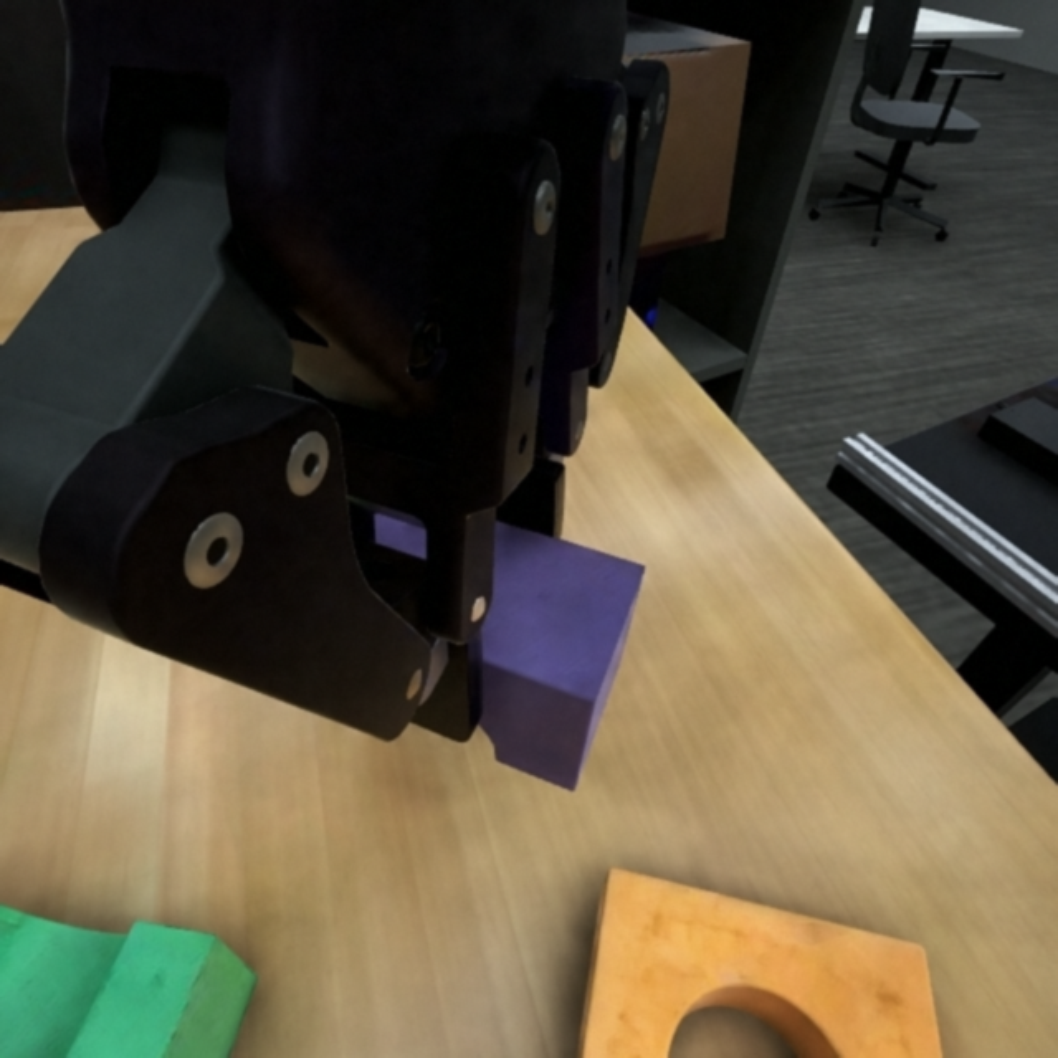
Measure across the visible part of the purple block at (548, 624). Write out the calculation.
Real size ≈ 5.1 cm
Edge pixels: (510, 766), (571, 542)
Apparent size = √((571 - 510)² + (766 - 542)²) = 232 px
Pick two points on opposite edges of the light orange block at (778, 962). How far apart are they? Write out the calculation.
Real size ≈ 7.7 cm
Edge pixels: (590, 962), (927, 962)
Apparent size = 927 - 590 = 337 px
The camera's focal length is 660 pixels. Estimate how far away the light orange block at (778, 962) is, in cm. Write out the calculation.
Depth = focal length × real size / apparent size = 660 × 7.7 / 337 = 15.1 cm
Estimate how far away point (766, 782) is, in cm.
20.3
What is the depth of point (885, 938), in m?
0.15
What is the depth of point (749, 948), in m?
0.15
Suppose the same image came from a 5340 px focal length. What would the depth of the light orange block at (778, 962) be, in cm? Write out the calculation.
Depth = focal length × real size / apparent size = 5340 × 7.7 / 337 = 122.0 cm
